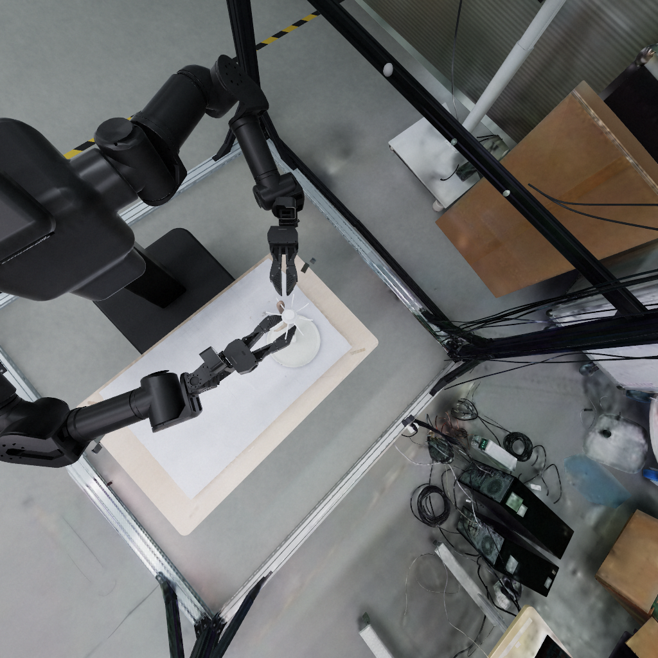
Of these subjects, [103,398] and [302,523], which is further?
[302,523]

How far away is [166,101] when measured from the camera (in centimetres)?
55.8

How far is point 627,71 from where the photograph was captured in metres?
1.163

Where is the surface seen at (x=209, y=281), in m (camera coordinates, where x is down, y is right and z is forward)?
(-0.248, -0.620, 1.387)

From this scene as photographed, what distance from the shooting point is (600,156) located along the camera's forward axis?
1.203m

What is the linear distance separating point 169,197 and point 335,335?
27.50 inches

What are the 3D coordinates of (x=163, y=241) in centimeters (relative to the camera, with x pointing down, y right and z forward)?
(-45.6, -86.1, 139.4)

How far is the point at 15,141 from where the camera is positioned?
45.0cm

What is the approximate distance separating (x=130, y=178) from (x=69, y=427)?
538 millimetres

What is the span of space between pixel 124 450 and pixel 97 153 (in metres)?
0.922

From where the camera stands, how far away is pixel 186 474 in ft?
3.071

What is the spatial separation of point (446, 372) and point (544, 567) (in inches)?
40.65

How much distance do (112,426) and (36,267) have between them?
13.82 inches

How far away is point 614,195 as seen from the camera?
1233 millimetres

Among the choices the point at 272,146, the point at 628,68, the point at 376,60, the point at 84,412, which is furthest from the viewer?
the point at 272,146

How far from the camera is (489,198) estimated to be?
5.341 feet

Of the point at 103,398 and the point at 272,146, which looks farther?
the point at 272,146

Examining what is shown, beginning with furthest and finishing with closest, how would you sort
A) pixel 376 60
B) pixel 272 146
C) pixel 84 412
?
pixel 272 146, pixel 376 60, pixel 84 412

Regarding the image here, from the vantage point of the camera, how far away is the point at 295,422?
103.0cm

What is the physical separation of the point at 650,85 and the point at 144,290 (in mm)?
2312

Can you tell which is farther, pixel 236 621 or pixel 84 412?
pixel 236 621

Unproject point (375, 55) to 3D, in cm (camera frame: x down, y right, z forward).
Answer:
(-93.2, 15.9, 91.3)

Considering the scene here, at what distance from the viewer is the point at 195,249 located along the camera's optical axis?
1407mm
